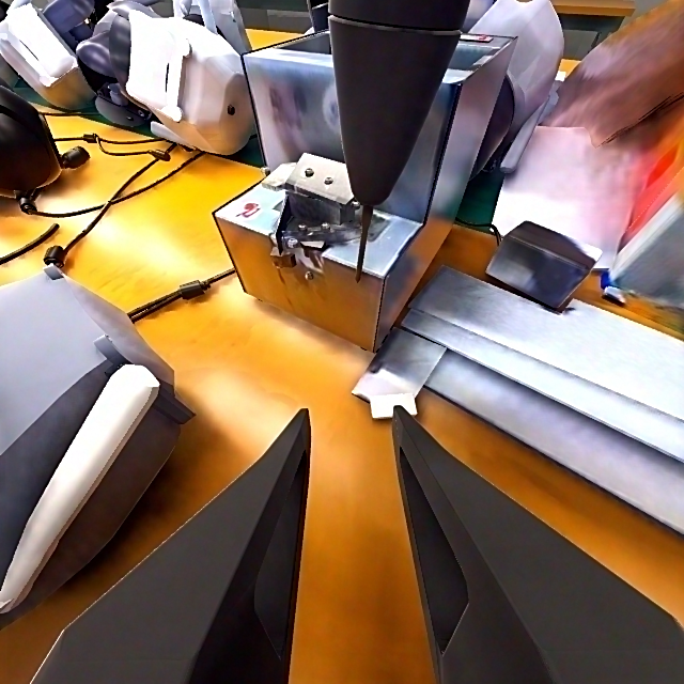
the dark grey angular block seen at column 539, row 250 relative to the jaws, all three axes please
Give it in mm.
=> Right: 149 millimeters; up: 35 millimeters; forward: 139 millimeters.
How far ahead, along the approach direction, is the spot at pixel column 556, row 234 from the gripper fingers? Give it in mm.
=> 163 millimeters.
From fingertips to the flat rectangular slab seen at column 391, row 372, what's the distance? Give it in mm.
=> 88 millimeters.
Is the spot at pixel column 556, row 234 further left than the gripper is? (yes/no)
=> No.
